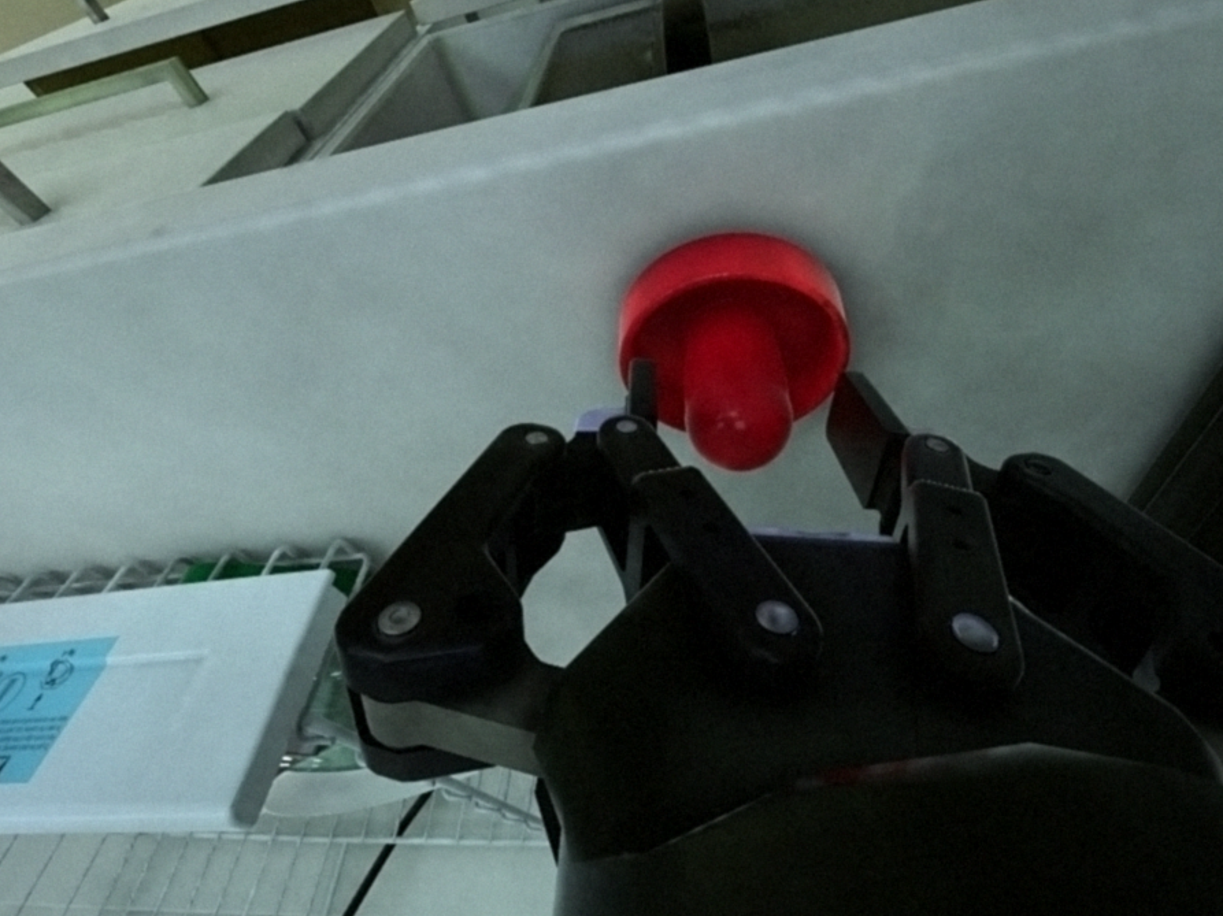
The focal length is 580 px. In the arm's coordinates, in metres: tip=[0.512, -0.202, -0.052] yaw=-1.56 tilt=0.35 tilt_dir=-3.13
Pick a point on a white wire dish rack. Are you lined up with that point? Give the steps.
White wire dish rack: at (26, 681)
Where the gripper would land: (731, 312)
Error right in the picture ~ -0.307 m
Error up in the picture ~ -0.189 m
Picture right, in the arm's axes = (cos(yaw), sin(yaw)) = (cos(-1.56), sin(-1.56)) = (0.011, -1.000)
Picture up, in the arm's axes = (-sin(yaw), cos(yaw)) = (1.000, 0.011)
Move = error right * picture right + error up * picture up = -0.307 * (0.011, -1.000) + (-0.189) * (1.000, 0.011) = (-0.192, 0.305) m
Target = tip + move = (0.512, -0.202) + (-0.192, 0.305) = (0.320, 0.103) m
Length of the move = sqrt((-0.192)**2 + 0.305**2) = 0.360 m
Lined up (within 0.02 m)? 0.360 >= 0.02, so no
